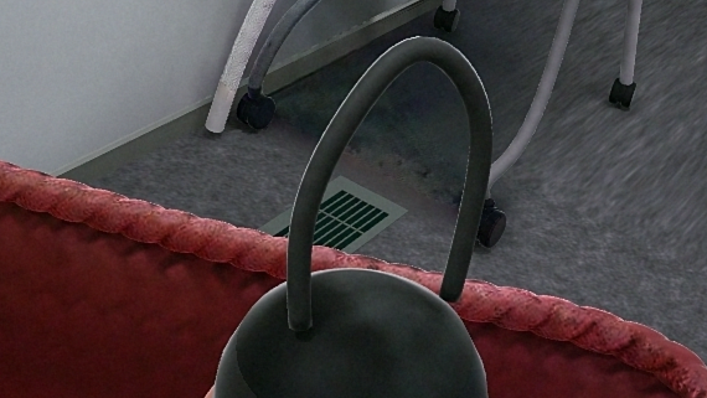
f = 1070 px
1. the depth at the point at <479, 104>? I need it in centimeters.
7.5 centimeters from the camera.
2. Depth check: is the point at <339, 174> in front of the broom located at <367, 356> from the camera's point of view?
No
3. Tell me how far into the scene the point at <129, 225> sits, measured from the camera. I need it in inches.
That's 14.5 inches.
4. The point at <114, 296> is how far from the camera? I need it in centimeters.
Around 38.5 centimeters.
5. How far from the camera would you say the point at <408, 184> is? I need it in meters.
2.044 meters, roughly.
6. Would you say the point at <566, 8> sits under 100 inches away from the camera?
Yes
